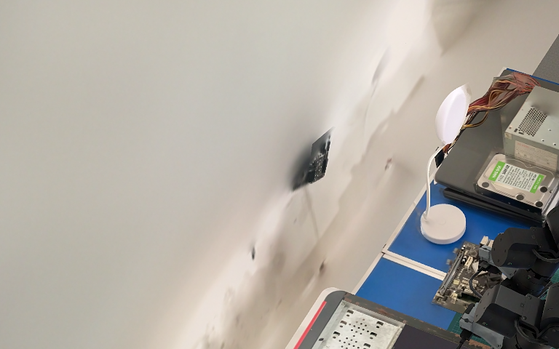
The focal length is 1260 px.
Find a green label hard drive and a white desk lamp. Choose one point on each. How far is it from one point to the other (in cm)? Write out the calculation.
Green label hard drive: at (520, 192), depth ~ 257.4 cm
White desk lamp: at (442, 226), depth ~ 261.3 cm
Gap in the image plane ~ 17.2 cm
Depth gap = 261.3 - 257.4 = 3.9 cm
Distance = sqrt(gap in the image plane**2 + depth gap**2) = sqrt(17.2**2 + 3.9**2) = 17.6 cm
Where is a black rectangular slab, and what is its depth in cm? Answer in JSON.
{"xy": [467, 200], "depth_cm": 265.1}
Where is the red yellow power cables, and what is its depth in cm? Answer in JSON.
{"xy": [512, 88], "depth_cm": 276.7}
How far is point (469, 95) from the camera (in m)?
2.54
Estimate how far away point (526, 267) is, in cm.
220.3
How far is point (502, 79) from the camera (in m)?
2.78
